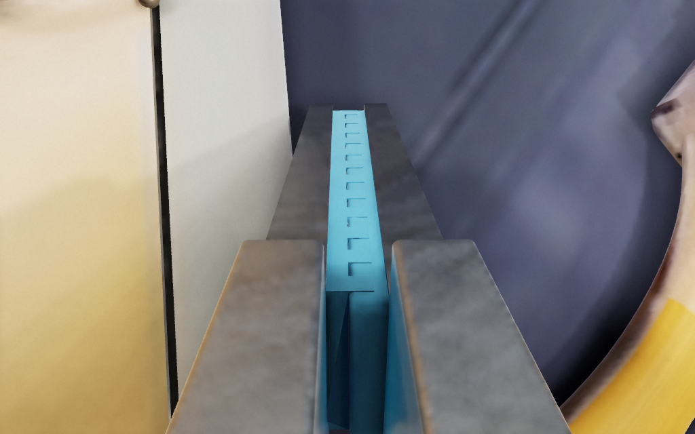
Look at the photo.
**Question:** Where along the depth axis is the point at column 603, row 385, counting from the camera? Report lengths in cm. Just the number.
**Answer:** 9.7

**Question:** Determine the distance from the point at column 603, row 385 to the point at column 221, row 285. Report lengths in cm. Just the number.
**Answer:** 7.1

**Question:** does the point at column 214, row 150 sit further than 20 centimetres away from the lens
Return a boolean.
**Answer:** False

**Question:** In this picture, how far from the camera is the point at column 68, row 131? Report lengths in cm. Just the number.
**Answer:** 7.7

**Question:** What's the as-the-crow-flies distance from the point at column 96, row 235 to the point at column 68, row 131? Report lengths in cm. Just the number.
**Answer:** 1.6

